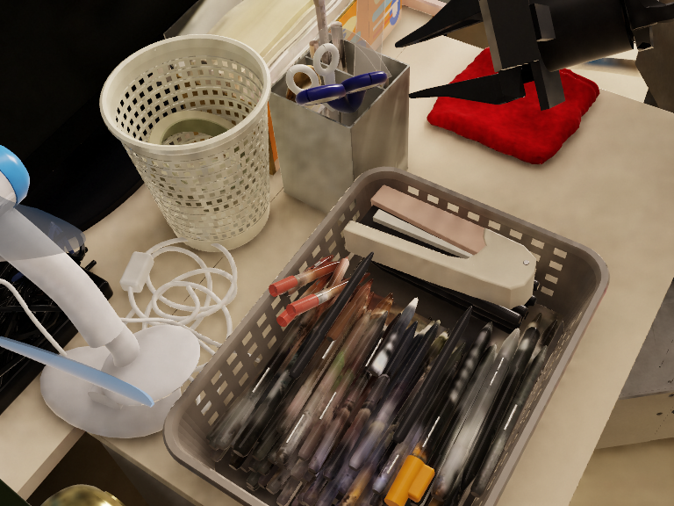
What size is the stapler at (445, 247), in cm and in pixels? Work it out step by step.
Actual size: about 14.8 cm
Edge pixels: (363, 217), (533, 281)
Size in pixels = sqrt((533 - 363)^2 + (281 - 217)^2) = 182 px
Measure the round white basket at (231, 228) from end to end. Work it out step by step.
Actual size: about 18.3 cm
Edge pixels: (153, 43), (266, 221)
Size in pixels = sqrt((266 - 153)^2 + (221 - 43)^2) = 211 px
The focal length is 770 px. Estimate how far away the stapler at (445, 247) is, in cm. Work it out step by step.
Distance = focal length * actual size / size in pixels = 770 * 14.8 / 182 = 62.6 cm
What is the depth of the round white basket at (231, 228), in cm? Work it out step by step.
Distance = focal length * actual size / size in pixels = 770 * 18.3 / 211 = 66.8 cm
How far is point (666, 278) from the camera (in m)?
0.659
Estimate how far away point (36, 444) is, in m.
0.602
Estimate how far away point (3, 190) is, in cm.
45.0
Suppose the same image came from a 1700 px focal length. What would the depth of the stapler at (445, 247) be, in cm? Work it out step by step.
Distance = focal length * actual size / size in pixels = 1700 * 14.8 / 182 = 138.2 cm
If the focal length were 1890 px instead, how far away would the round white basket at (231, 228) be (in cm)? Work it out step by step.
Distance = focal length * actual size / size in pixels = 1890 * 18.3 / 211 = 163.9 cm
